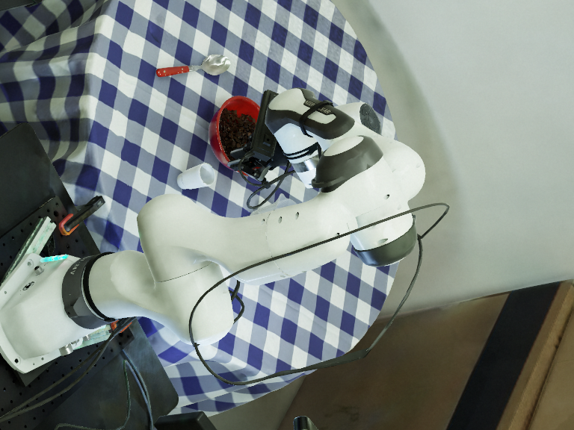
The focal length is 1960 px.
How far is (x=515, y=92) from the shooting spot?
4.378m

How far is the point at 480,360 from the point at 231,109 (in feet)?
3.580

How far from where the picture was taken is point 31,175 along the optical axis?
3486 millimetres

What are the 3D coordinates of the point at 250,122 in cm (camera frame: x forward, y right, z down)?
(391.3, -7.3, -18.5)

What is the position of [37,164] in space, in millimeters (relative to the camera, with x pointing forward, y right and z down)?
(3502, -446, -90)

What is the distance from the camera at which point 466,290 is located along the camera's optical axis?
4892 millimetres

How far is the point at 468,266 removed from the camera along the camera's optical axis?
15.847 feet

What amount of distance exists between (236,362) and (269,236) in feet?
2.551

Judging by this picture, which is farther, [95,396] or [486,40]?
[486,40]

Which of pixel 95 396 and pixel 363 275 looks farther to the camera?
pixel 363 275

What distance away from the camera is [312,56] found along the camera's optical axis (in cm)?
413.8

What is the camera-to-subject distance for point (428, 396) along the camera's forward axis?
4.648m

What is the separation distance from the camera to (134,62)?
374.2cm

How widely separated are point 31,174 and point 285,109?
18.57 inches

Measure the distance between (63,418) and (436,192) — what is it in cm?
152.7

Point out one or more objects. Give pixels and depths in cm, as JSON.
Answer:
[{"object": "spoon", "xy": [211, 61], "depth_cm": 389.3}, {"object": "red bowl", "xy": [238, 104], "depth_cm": 388.4}, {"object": "white cup", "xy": [201, 172], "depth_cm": 376.3}, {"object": "cable", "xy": [151, 427], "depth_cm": 357.3}]

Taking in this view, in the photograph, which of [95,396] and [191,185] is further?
[191,185]

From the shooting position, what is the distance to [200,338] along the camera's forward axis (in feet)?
10.391
